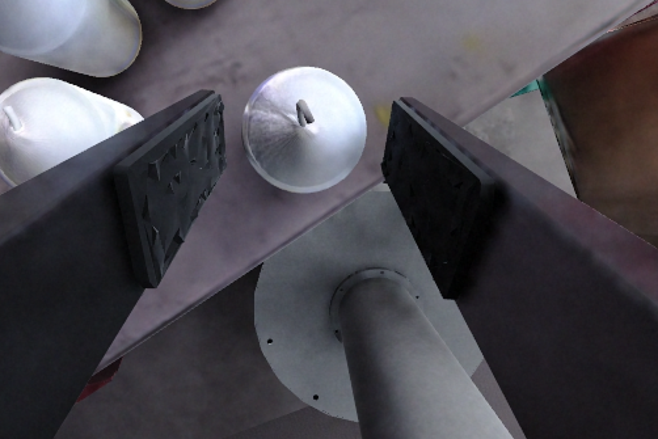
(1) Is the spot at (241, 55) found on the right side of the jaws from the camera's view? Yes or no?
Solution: No.
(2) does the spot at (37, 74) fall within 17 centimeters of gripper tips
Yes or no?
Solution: Yes.
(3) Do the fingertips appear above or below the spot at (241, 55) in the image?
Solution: Below.
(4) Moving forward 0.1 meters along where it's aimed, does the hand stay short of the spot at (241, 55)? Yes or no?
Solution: No.
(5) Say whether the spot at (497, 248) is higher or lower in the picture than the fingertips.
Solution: Lower.
